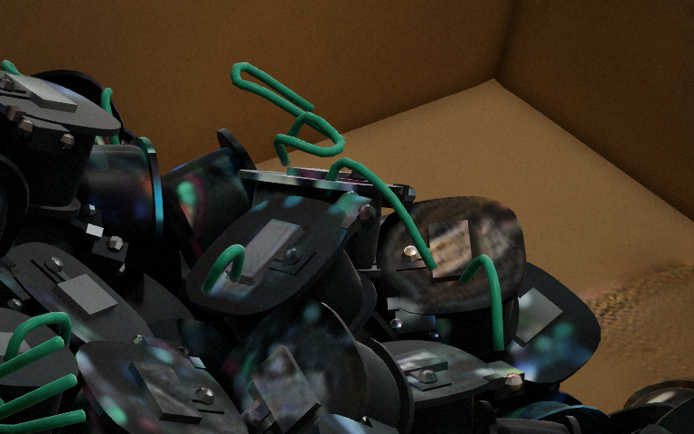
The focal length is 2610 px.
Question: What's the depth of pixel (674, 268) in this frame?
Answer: 776 millimeters, roughly.

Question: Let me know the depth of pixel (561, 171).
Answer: About 804 millimeters.

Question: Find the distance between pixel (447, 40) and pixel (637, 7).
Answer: Just about 59 millimeters.

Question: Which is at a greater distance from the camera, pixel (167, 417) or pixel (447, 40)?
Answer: Pixel (447, 40).

